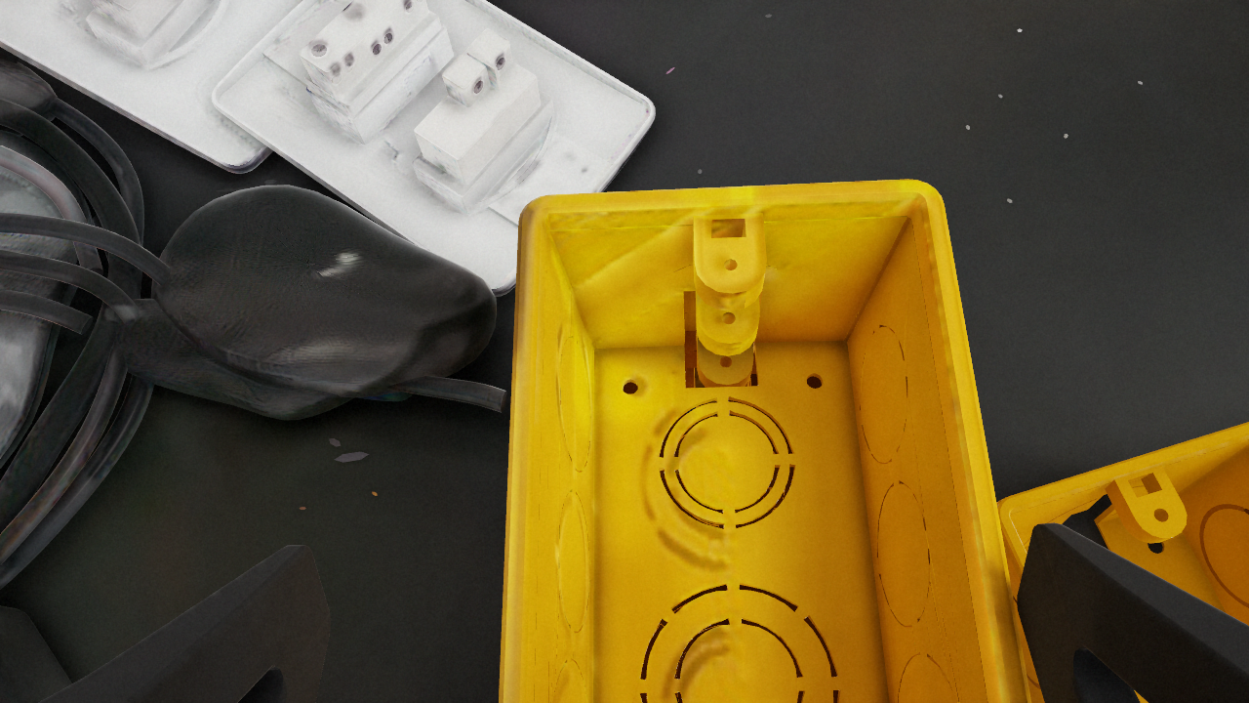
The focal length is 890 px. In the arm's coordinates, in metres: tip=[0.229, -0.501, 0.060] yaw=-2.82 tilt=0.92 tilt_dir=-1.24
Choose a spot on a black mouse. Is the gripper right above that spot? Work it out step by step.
Black mouse: at (366, 311)
Going straight down, the gripper lands at: (670, 616)
Gap right in the picture ≈ -0.074 m
Gap up in the picture ≈ 0.079 m
Picture right, in the arm's axes = (cos(yaw), sin(yaw)) = (cos(-2.82), sin(-2.82)) = (-0.949, -0.316)
Picture up, in the arm's axes = (-sin(yaw), cos(yaw)) = (0.316, -0.949)
Move = gap right · picture right + gap up · picture up = -0.074 · (-0.949, -0.316) + 0.079 · (0.316, -0.949) = (0.095, -0.052) m
Goal = tip + move = (0.229, -0.501) + (0.095, -0.052) = (0.324, -0.553) m
Length of the move = √(0.095² + (-0.052)²) = 0.108 m
Lined up (within 0.02 m)? 0.108 ≥ 0.02, so no
